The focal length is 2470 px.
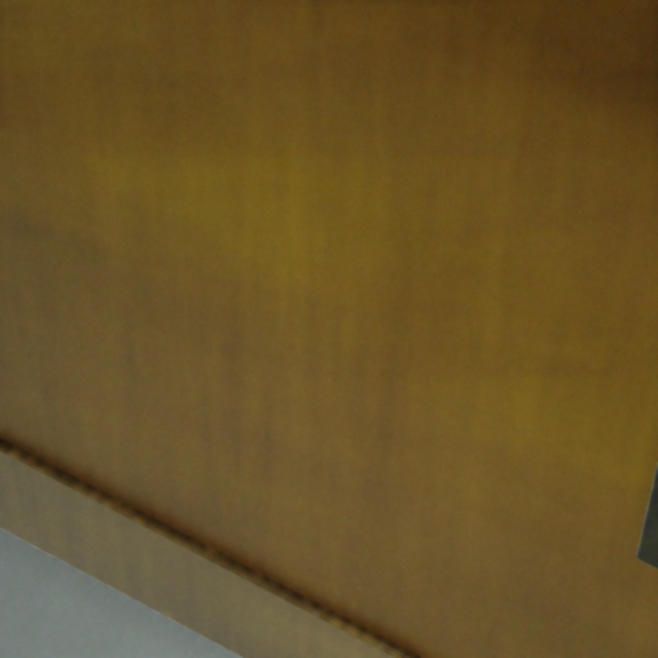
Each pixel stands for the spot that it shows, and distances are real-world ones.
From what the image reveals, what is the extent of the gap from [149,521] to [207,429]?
2.24 inches

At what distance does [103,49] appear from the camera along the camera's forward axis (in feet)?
1.661

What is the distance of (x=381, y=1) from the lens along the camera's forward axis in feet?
1.474

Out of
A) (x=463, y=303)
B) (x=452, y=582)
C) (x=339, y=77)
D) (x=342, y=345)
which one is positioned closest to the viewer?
(x=339, y=77)

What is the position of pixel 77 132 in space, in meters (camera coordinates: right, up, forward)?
(-0.054, 0.043, 0.533)

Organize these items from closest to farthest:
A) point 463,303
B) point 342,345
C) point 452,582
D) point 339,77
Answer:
1. point 339,77
2. point 463,303
3. point 342,345
4. point 452,582

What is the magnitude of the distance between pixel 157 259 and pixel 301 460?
0.064 m

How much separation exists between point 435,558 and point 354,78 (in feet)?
0.503

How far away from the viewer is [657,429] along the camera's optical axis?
49.8cm

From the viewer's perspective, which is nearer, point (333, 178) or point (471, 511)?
point (333, 178)

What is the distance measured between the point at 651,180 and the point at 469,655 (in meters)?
0.196

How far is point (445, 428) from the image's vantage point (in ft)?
1.770

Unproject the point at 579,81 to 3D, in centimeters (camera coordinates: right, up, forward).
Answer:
(4.4, 4.4, 43.7)

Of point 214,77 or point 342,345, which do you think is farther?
point 342,345

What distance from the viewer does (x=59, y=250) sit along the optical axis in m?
0.573

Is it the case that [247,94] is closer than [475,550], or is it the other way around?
[247,94]

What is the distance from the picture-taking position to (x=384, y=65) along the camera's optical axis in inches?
18.19

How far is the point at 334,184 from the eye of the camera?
0.497 m

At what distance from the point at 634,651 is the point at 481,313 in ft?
0.350

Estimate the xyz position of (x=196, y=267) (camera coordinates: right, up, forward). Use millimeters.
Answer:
(-29, 14, 547)

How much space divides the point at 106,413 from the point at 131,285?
0.060 metres

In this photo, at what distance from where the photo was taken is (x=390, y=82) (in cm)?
46.5

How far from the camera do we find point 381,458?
22.15 inches
